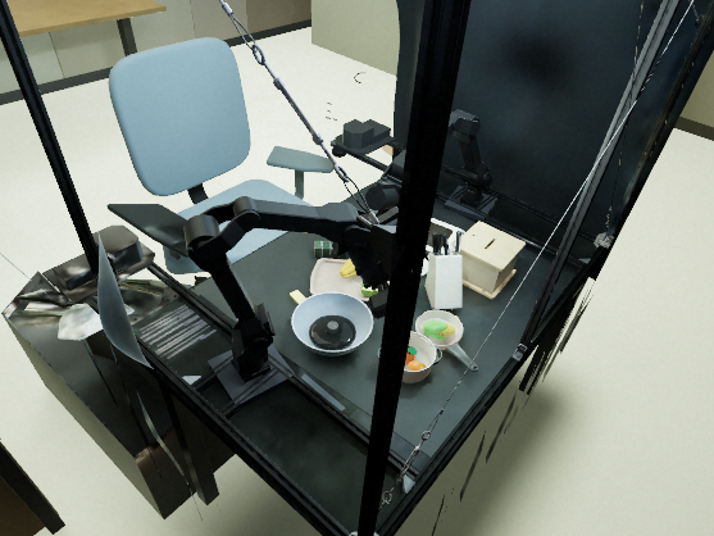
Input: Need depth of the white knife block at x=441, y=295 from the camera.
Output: From the viewpoint of this photo, the white knife block at x=441, y=295 is 1.27 metres away.
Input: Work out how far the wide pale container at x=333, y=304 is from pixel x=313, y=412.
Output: The real-world distance between the wide pale container at x=333, y=304 and pixel x=313, y=412 is approximately 0.30 metres.
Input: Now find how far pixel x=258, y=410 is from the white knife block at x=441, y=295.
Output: The distance separating the white knife block at x=441, y=295 and pixel x=258, y=410 is roughly 0.53 metres.
